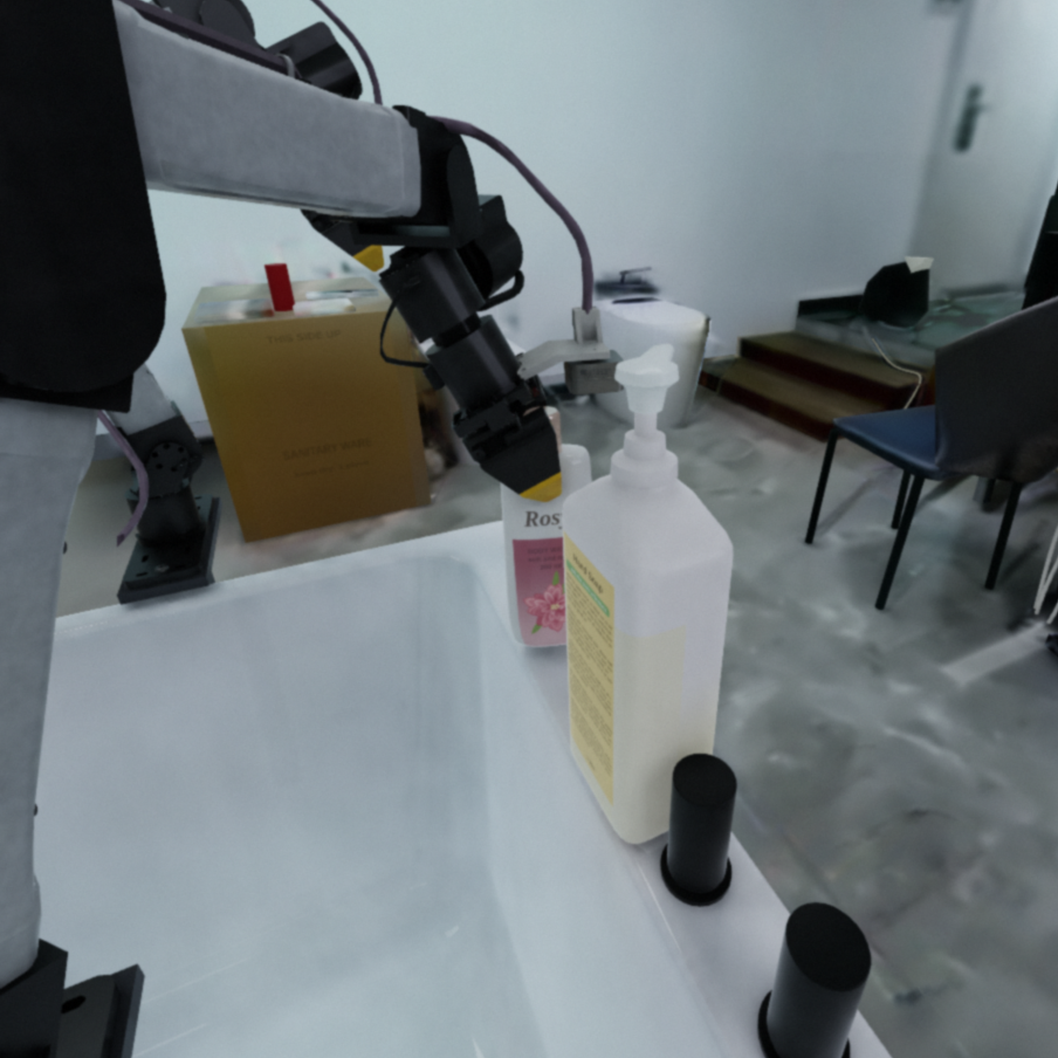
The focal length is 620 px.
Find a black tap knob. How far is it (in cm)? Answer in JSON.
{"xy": [826, 961], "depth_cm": 27.5}
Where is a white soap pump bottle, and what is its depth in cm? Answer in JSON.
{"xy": [670, 619], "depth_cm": 33.4}
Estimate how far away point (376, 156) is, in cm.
32.6
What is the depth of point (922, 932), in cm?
89.3
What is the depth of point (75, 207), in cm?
18.3
